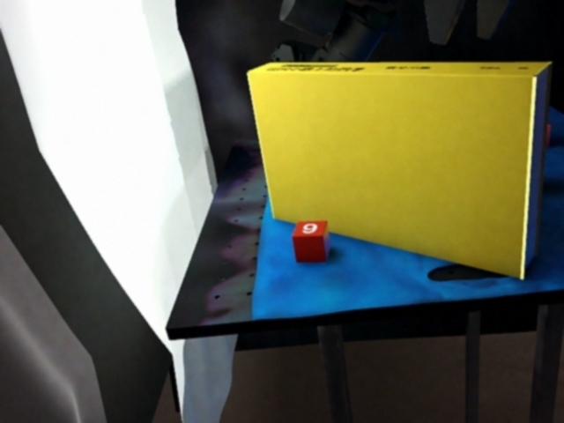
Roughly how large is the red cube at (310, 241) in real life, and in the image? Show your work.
True size ≈ 4.1 cm
Endpoints: (310, 221), (311, 262)
Size in the image = √((311 − 310)² + (262 − 221)²) = 41 px
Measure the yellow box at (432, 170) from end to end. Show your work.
True size ≈ 27.2 cm
Endpoints: (264, 171), (543, 170)
Size in the image = √((543 − 264)² + (171 − 170)²) = 279 px
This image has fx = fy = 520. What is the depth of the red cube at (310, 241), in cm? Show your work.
Depth = focal length × true size / size in the image = 520 × 4.1 / 41 = 52.0 cm
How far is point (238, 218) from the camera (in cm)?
61.2
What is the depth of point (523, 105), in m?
0.36
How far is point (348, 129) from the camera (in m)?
0.47
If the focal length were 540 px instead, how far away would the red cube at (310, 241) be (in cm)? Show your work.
Depth = focal length × true size / size in the image = 540 × 4.1 / 41 = 54.0 cm
